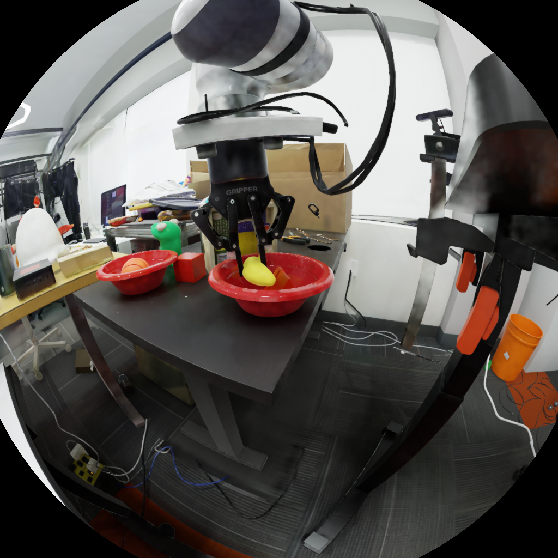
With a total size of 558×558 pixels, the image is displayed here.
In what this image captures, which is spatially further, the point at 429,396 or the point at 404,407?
the point at 404,407

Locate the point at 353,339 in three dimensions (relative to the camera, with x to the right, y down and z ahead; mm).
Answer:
(509, 409, 1364)

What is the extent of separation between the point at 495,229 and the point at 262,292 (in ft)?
0.93

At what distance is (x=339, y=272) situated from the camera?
4.672 ft

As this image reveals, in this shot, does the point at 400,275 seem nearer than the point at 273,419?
No

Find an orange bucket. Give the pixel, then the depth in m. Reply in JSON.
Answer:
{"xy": [508, 356], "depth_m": 0.725}

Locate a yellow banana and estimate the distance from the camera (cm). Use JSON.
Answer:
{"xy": [254, 272], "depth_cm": 26.4}

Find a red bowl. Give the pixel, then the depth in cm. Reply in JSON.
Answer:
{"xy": [150, 274], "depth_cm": 32.5}

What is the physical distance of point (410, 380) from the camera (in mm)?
971

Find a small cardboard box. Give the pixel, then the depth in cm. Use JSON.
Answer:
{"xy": [104, 254], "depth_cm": 44.0}

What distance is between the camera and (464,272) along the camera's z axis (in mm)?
293

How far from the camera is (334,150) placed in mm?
769

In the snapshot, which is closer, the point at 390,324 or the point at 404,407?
the point at 404,407

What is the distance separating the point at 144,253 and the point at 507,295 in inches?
23.99

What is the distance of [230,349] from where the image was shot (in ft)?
0.72

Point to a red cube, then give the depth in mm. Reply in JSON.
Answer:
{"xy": [189, 266], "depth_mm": 375}

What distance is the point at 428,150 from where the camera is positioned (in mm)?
146

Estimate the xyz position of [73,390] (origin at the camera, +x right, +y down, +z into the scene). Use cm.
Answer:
(-120.5, 65.6, 71.7)

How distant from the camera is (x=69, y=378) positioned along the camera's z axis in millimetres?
782

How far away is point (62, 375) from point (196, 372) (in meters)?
1.54

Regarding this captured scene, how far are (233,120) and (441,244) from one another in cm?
21.7

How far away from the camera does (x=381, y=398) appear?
0.89 meters
